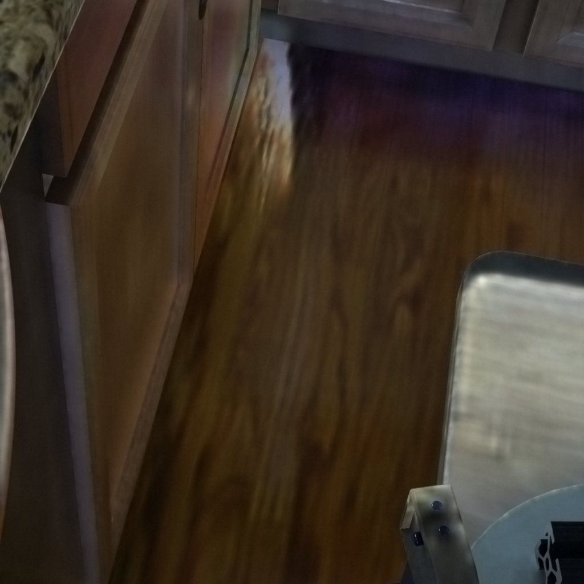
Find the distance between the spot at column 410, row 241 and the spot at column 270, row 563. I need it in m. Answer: 0.53
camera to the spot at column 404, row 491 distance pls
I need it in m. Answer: 1.42
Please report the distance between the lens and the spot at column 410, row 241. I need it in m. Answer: 1.67
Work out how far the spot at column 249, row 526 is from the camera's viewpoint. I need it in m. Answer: 1.37
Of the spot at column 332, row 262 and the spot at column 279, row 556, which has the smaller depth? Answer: spot at column 279, row 556
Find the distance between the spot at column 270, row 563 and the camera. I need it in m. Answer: 1.34
